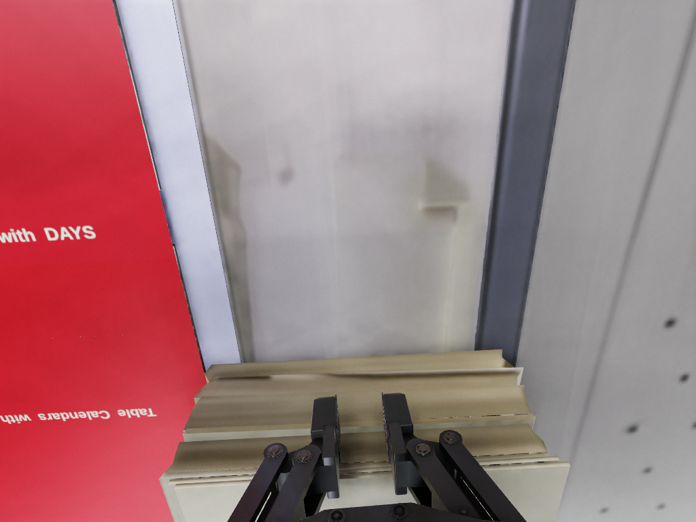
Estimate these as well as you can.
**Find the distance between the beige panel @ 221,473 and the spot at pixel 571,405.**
200mm

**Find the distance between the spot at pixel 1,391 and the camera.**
249mm

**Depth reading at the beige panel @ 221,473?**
187mm

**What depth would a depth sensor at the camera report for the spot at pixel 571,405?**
268mm

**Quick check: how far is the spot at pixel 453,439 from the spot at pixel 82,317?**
187mm

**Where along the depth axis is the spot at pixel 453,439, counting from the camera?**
145mm

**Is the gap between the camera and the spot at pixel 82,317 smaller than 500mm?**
Yes

